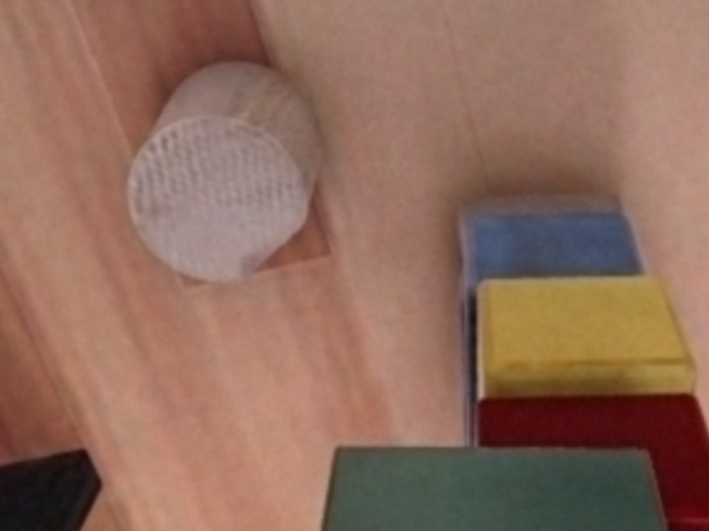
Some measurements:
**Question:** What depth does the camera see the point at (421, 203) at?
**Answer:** 23.7 cm.

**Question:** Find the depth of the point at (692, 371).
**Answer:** 16.6 cm.

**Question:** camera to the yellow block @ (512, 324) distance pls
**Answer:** 17.8 cm.

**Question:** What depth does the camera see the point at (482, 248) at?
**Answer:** 20.8 cm.

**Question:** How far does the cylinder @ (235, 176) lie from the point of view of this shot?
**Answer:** 20.5 cm.

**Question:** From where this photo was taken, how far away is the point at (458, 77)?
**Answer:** 22.7 cm.

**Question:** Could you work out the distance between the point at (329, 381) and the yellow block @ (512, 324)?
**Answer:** 8.2 cm.

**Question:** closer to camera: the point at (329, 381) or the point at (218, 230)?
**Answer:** The point at (218, 230).

